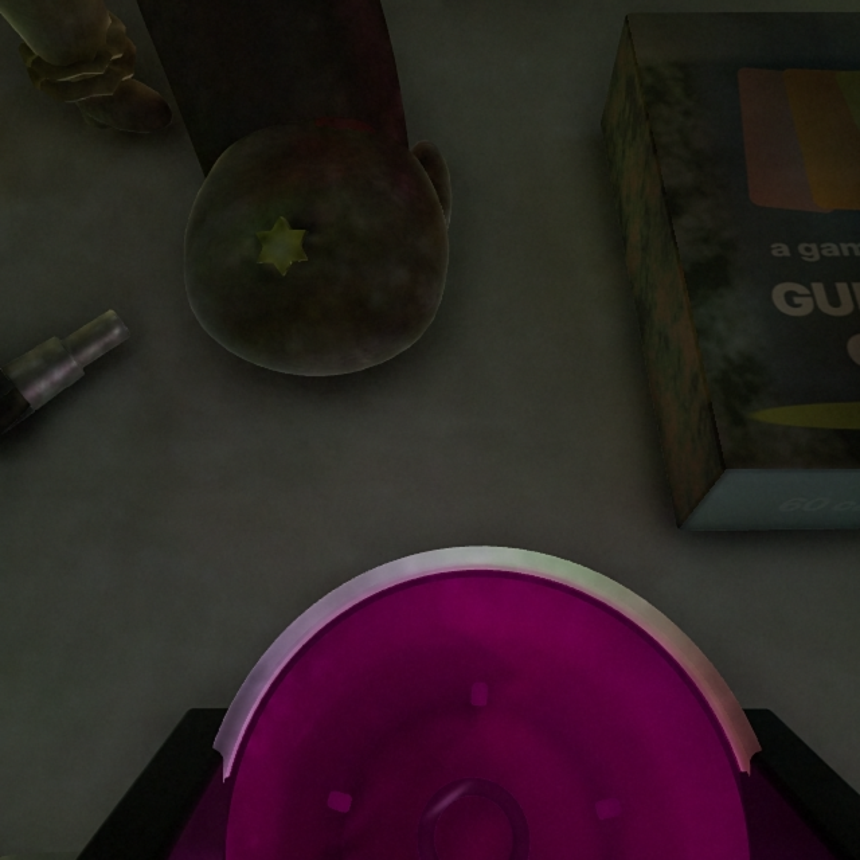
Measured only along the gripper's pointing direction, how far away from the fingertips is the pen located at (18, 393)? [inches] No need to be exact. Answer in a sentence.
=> Looking down the gripper's axis, the fingertips are behind the pen located at (18, 393) by 2 inches.
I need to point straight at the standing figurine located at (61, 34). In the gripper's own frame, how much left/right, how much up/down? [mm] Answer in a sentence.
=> It's 78 millimetres left and 117 millimetres up in the gripper's frame.
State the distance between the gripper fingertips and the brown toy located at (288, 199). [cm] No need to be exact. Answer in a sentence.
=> Measured at the fingertips, my distance to the brown toy located at (288, 199) is 9 centimetres.
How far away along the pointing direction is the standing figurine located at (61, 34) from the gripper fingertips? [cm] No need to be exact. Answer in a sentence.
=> In the pointing direction, the distance still to close between the jaws and the standing figurine located at (61, 34) is 7 centimetres.
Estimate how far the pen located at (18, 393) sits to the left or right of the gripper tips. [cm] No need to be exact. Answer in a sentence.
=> To line the gripper up with the pen located at (18, 393), it needs to move 8 centimetres left.
